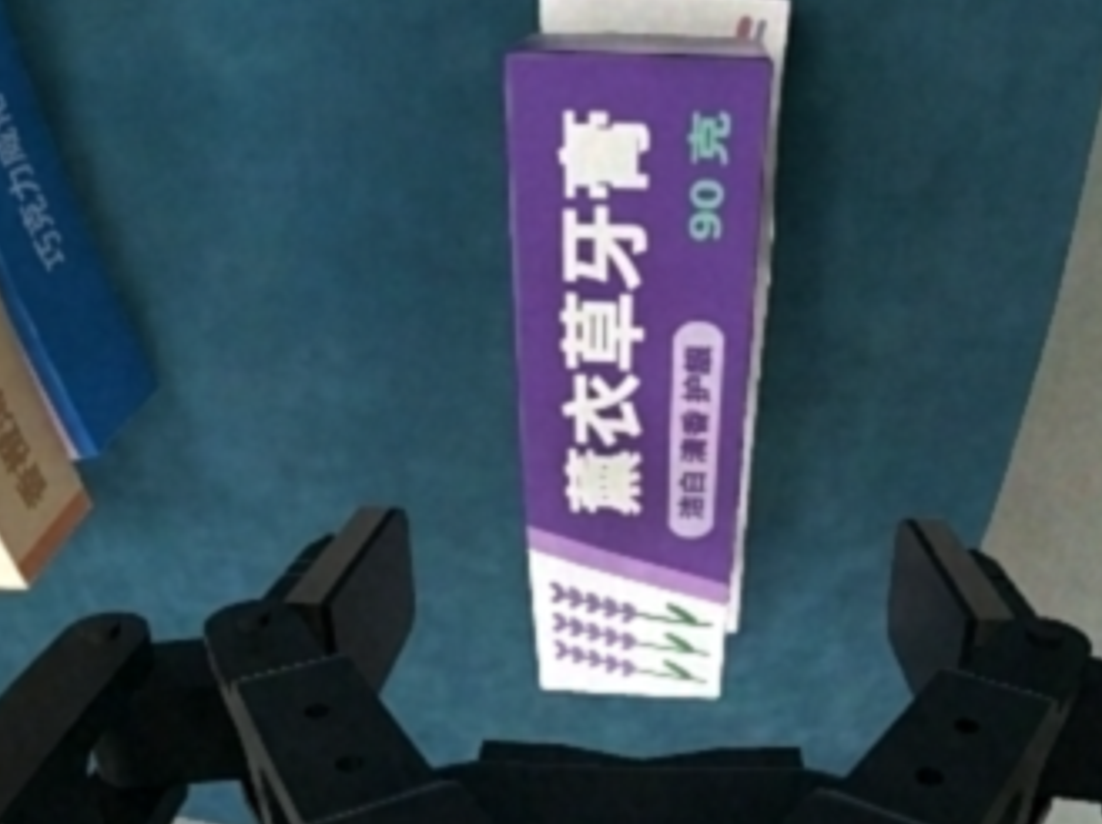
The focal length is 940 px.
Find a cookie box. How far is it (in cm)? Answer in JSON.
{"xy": [38, 216], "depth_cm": 23.9}
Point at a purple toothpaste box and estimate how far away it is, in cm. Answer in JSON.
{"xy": [621, 584], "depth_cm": 25.2}
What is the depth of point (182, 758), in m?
0.097
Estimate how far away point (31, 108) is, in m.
0.236
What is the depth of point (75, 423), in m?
0.251
